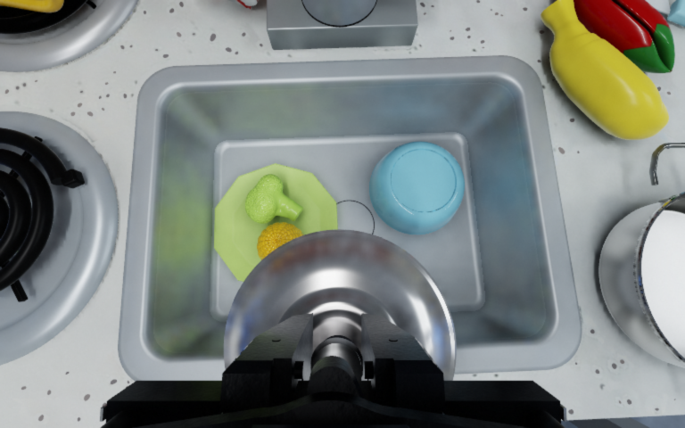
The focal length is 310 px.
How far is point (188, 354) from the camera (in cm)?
17.6
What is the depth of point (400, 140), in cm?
26.8
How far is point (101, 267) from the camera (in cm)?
17.9
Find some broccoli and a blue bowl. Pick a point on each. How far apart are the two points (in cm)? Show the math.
Broccoli: pixel (260, 209), depth ~ 23.1 cm
Blue bowl: pixel (424, 187), depth ~ 23.3 cm
Difference in the image plane ~ 12.2 cm
Depth difference = 23.3 - 23.1 = 0.2 cm
Straight-line distance = sqrt(difference in the image plane**2 + depth difference**2) = sqrt(12.2**2 + 0.2**2) = 12.2 cm
